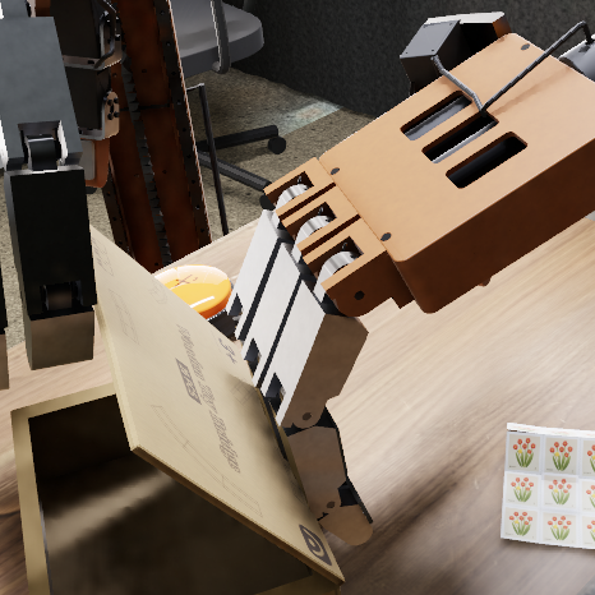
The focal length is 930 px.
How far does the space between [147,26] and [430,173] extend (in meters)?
0.879

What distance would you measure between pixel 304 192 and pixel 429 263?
9.1 cm

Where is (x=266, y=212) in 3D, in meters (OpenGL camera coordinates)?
(-0.017, 0.045, -0.494)

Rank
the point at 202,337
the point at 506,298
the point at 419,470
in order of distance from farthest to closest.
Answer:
the point at 506,298 → the point at 419,470 → the point at 202,337

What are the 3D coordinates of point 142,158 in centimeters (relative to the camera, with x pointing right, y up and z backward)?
(-21.5, 19.2, -129.2)

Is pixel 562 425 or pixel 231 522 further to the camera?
pixel 562 425

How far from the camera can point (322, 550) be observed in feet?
1.458

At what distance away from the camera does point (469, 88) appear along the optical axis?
46.2 centimetres

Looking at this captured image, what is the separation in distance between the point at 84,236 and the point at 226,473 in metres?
0.122

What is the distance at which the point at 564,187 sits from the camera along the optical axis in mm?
407

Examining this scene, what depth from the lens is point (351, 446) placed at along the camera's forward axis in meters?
0.611

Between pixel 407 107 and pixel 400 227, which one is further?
pixel 407 107

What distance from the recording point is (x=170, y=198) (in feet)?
4.481

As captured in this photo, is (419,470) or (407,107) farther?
(419,470)

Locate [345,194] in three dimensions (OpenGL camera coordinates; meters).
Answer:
(0.024, 0.051, -0.459)

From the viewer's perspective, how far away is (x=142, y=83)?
4.148ft

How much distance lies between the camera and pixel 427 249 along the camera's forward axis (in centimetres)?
40.3

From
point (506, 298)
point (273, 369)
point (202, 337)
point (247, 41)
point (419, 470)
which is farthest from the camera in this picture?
point (247, 41)

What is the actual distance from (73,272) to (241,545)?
21.8 centimetres

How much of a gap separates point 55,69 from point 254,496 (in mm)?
208

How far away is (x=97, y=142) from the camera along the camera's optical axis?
0.564 meters

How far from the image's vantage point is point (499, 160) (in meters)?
0.446

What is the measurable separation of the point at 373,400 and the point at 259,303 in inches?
7.56
